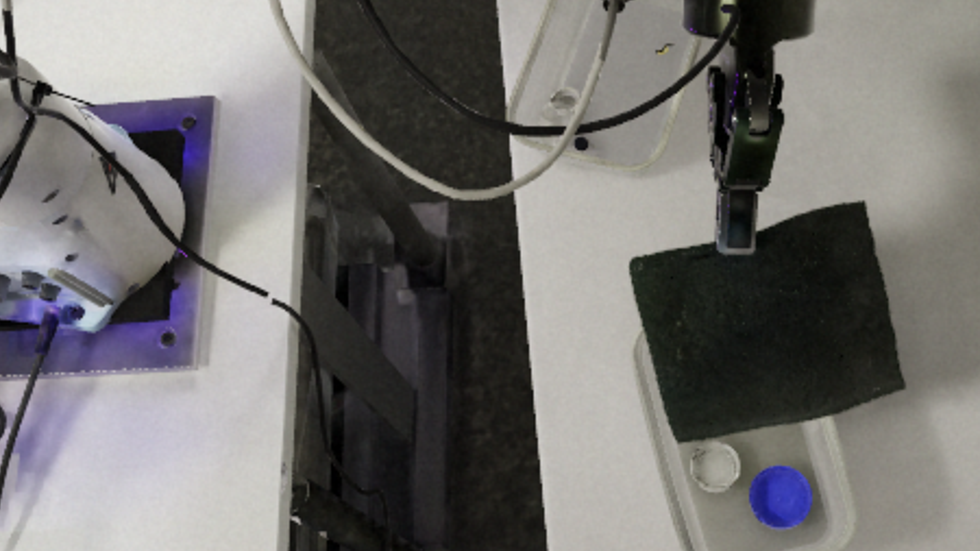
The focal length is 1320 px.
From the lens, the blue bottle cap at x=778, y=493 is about 85.6 cm away.
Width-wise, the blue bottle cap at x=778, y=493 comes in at 4.0 cm.
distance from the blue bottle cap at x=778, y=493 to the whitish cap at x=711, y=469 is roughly 4.6 cm
